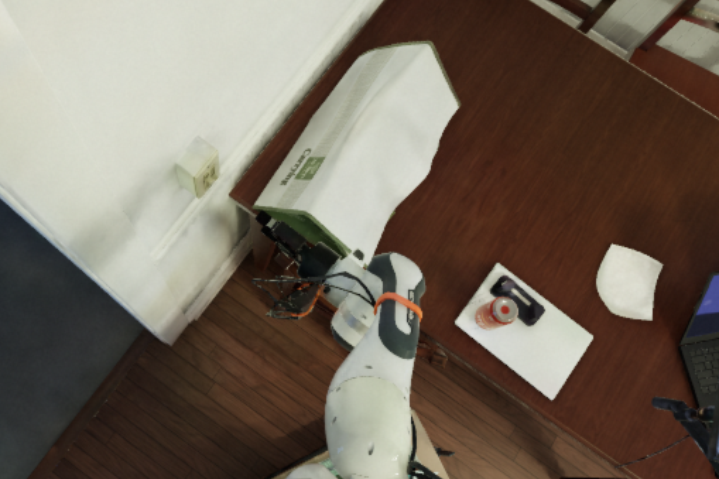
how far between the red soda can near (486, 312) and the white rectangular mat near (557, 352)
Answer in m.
0.24 m.
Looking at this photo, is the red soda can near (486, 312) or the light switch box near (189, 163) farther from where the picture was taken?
The red soda can.
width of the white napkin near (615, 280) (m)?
0.15 m.
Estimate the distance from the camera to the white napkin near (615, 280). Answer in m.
1.55 m.
